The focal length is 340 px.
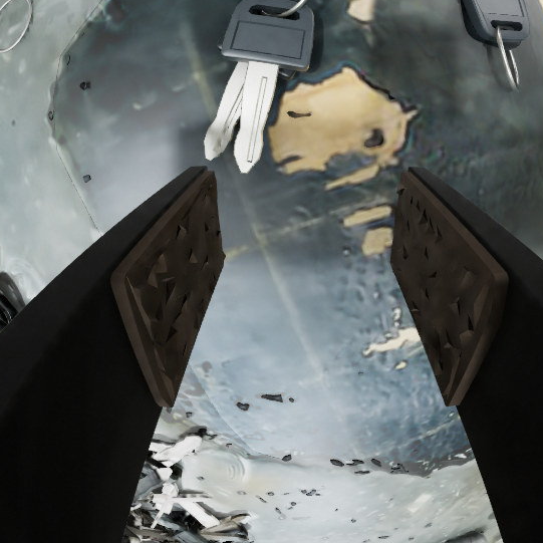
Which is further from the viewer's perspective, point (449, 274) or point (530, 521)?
point (449, 274)

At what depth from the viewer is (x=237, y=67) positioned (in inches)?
3.58

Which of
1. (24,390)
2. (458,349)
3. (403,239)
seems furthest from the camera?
(403,239)

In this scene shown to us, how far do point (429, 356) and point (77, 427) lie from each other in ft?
0.169

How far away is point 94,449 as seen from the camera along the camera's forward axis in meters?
0.031

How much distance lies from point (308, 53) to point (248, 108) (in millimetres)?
23

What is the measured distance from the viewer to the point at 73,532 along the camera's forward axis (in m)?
0.024

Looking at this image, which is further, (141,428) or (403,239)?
(403,239)

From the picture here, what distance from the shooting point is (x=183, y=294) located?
0.057m

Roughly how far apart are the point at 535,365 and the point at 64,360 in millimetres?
46

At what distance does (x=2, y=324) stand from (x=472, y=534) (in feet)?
1.080

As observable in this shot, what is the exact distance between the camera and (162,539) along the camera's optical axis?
5.91 inches

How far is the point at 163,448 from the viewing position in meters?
0.142

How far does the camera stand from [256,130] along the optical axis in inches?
3.66

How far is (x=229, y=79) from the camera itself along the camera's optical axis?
0.304ft

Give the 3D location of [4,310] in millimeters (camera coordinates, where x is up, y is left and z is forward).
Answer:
(-20, 111, 114)

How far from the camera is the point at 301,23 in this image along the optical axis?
0.258ft

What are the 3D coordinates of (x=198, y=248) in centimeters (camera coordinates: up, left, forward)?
(0.4, 1.4, 6.4)

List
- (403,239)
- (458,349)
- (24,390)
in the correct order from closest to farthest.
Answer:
(24,390)
(458,349)
(403,239)

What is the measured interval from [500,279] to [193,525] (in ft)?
0.687

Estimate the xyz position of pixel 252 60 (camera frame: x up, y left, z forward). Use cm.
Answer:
(5.9, 0.7, 8.4)

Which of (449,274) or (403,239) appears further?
(403,239)
